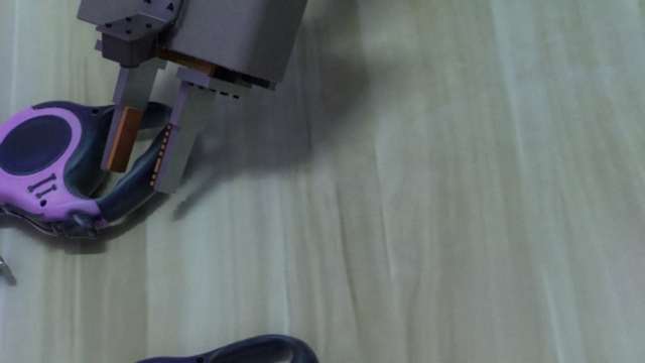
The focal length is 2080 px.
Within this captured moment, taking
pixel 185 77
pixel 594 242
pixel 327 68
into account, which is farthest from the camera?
pixel 327 68

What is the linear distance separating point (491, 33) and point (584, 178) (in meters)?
0.138

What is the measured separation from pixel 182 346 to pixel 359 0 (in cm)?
26.8

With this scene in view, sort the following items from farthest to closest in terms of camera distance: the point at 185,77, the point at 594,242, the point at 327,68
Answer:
the point at 327,68 > the point at 185,77 > the point at 594,242

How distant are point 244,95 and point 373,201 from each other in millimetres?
98

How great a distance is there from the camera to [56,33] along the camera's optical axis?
1.364 meters

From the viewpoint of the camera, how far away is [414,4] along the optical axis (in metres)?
1.271

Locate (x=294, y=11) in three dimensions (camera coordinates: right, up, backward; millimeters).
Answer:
(-16, 96, -1175)

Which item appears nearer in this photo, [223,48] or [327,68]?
[223,48]

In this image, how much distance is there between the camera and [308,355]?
1.079 m

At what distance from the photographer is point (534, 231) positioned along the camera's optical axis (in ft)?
3.673

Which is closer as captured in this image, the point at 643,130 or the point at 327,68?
the point at 643,130

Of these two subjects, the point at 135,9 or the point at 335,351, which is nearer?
the point at 335,351

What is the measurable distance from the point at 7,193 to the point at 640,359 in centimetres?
40.3

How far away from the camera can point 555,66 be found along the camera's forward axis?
1198 millimetres

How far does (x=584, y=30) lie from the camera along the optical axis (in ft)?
3.968

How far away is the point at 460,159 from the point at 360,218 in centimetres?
6.5

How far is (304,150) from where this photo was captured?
3.993ft

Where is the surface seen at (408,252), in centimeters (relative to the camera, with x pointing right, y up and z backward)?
(4.7, -3.9, -113.8)

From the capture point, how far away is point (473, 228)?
113.5 cm

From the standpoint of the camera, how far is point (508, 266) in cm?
110.9

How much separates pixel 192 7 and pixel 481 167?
18.6 centimetres

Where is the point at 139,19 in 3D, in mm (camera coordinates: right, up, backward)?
(-104, 92, -1189)
